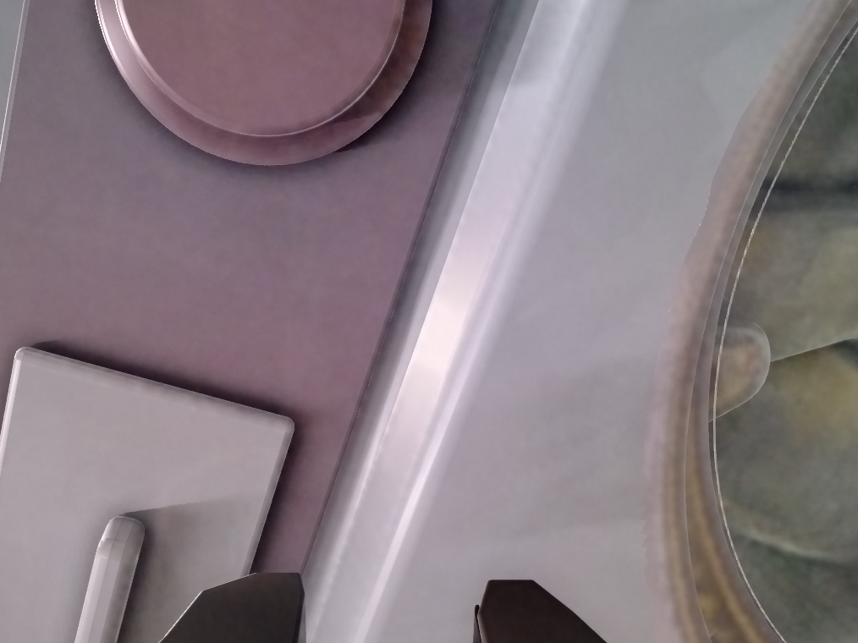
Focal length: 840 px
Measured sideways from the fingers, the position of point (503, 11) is 2 cm right.
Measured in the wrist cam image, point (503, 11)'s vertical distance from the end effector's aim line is 8 cm up.
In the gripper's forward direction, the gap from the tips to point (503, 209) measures 4 cm.
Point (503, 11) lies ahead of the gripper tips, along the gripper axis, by 5 cm.
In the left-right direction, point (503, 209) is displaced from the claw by 2 cm right.
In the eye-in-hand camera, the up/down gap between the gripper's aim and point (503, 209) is 5 cm up.
